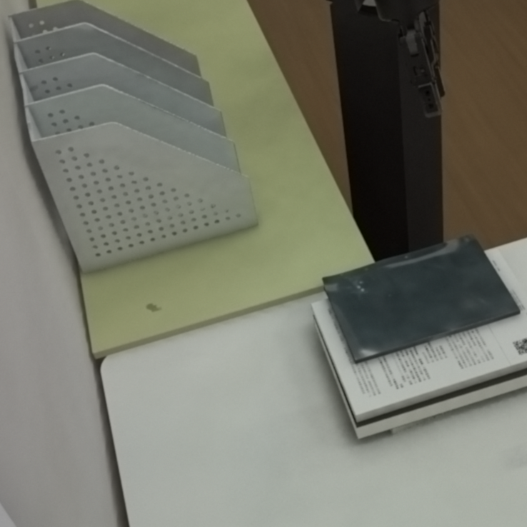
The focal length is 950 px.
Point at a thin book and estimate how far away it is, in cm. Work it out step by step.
Pixel: (461, 291)
Opposite edges: (338, 321), (497, 273)
Span in pixels = sqrt((497 - 338)^2 + (321 - 273)^2) = 166 px
Actual span: about 21.1 cm
Depth = focal length * actual span / span in pixels = 950 * 21.1 / 166 = 120.8 cm
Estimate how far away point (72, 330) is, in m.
1.159
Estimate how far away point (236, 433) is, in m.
1.141
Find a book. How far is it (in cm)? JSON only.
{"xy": [514, 382], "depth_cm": 111.8}
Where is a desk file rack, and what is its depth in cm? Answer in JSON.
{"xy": [103, 137], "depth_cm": 119.2}
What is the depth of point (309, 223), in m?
1.366
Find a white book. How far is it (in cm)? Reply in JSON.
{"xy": [419, 378], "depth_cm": 110.8}
